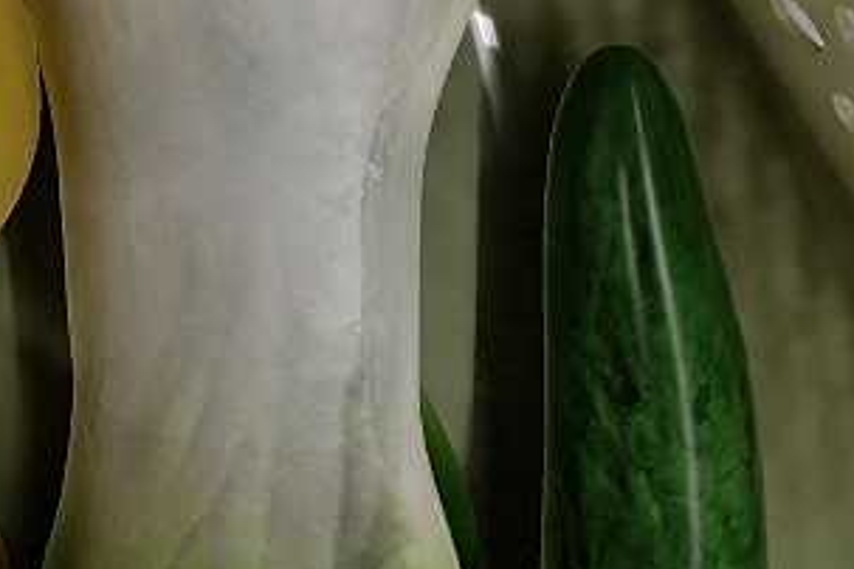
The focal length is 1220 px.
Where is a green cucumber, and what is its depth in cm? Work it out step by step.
Position in the image: (624, 359)
Edge pixels: (544, 335), (743, 335)
Span in pixels = 743 − 544 = 199 px
True span ≈ 2.2 cm
Distance = focal length × true span / span in pixels = 1220 × 2.2 / 199 = 13.5 cm
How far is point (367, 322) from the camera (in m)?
0.12
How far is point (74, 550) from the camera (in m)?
0.14
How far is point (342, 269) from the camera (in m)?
0.12
